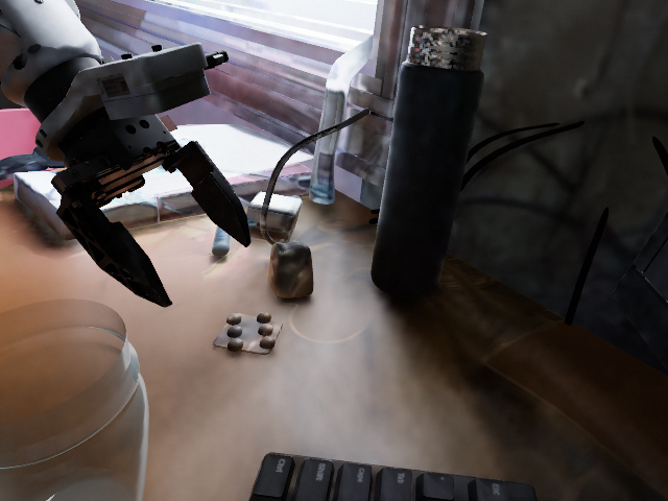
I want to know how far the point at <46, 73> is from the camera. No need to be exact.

28 centimetres

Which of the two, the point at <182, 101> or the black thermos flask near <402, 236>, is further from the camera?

The black thermos flask near <402, 236>

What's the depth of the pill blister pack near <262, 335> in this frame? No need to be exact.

36 centimetres

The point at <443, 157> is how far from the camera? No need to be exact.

37 centimetres

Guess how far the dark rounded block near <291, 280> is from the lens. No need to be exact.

41 centimetres

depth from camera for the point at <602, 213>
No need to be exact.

38 centimetres

